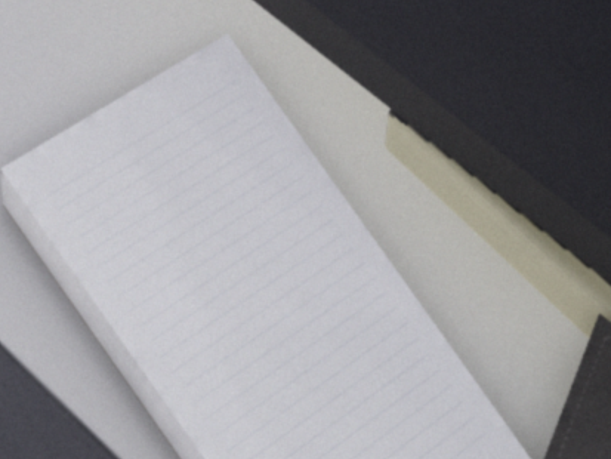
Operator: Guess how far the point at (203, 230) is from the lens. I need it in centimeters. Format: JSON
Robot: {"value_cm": 103.7}
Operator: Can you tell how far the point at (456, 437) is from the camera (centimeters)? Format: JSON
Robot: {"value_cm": 98.4}
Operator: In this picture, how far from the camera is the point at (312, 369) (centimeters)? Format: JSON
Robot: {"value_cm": 100.0}
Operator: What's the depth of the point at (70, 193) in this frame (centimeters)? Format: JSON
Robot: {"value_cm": 104.5}
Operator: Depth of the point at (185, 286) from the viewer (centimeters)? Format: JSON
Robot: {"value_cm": 102.0}
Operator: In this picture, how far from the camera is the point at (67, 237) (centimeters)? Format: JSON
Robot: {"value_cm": 103.2}
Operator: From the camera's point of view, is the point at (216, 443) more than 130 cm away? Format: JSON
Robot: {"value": false}
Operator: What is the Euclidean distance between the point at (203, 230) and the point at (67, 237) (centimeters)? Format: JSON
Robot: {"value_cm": 5.3}
